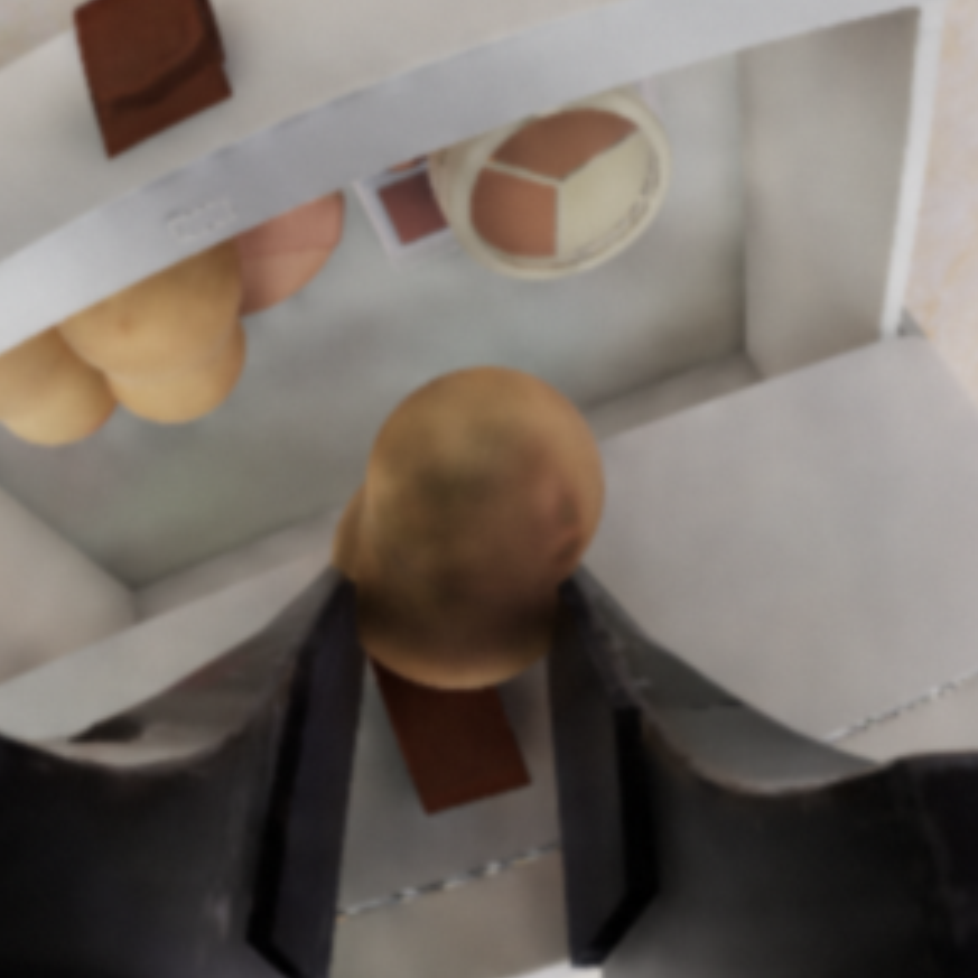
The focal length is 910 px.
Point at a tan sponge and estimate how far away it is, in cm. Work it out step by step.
Pixel: (472, 606)
Opposite edges: (363, 484), (577, 570)
Size in the image = √((577 - 363)² + (570 - 484)²) = 231 px
Actual size ≈ 3.2 cm
Distance from the camera = focal length × actual size / size in the image = 910 × 3.2 / 231 = 12.6 cm
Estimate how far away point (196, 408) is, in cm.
18.9
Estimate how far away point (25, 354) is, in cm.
16.8
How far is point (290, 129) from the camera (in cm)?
11.1
